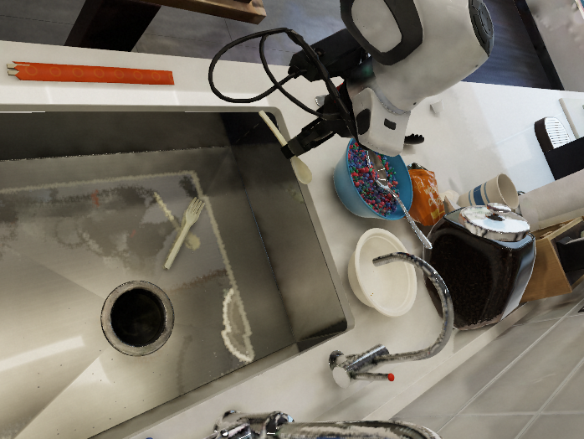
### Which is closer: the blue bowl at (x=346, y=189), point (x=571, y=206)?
The blue bowl at (x=346, y=189), it seems.

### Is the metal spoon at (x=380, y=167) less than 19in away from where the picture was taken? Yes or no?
no

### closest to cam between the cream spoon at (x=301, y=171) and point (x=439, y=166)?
It's the cream spoon at (x=301, y=171).

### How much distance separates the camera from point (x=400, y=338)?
33.9in.

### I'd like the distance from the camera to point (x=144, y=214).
It's 32.2in away.

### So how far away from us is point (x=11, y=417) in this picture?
About 24.2in.

